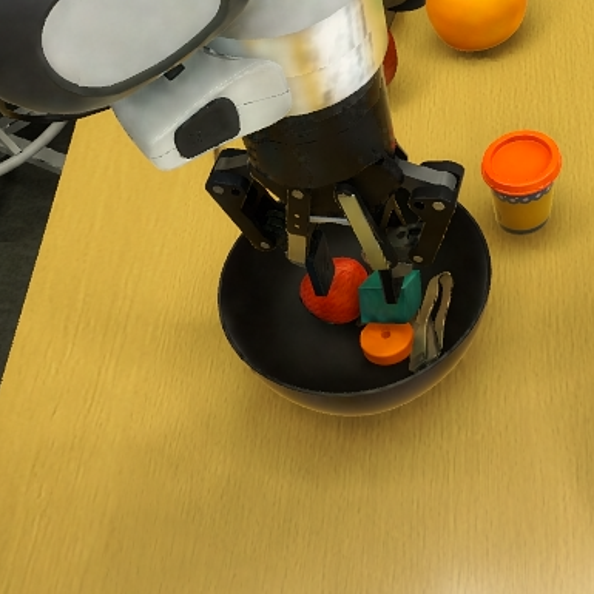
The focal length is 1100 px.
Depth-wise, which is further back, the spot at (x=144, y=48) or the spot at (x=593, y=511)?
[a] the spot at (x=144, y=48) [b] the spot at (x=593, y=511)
b
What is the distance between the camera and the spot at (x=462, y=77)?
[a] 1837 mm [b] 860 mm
b
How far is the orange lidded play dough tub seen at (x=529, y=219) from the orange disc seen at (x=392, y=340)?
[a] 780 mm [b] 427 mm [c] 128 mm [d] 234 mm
c
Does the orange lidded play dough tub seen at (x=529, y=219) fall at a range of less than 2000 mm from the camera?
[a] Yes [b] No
a
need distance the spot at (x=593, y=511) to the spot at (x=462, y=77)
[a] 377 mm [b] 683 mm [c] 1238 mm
a
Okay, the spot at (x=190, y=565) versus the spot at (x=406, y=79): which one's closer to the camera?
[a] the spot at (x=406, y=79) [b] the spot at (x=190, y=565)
b
